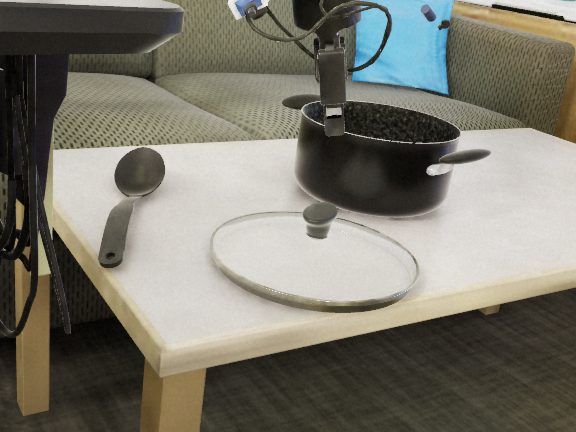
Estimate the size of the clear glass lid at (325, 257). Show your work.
Actual span ≈ 23.0 cm
Edge pixels: (213, 257), (415, 257)
Apparent span = 415 - 213 = 202 px
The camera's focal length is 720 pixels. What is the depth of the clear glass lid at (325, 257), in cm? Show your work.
Distance from the camera = focal length × actual span / apparent span = 720 × 23.0 / 202 = 82.0 cm
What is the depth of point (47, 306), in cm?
113.4
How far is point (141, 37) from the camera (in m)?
0.32
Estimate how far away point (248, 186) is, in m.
1.03
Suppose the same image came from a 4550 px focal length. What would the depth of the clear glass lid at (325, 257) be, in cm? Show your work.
Distance from the camera = focal length × actual span / apparent span = 4550 × 23.0 / 202 = 518.1 cm
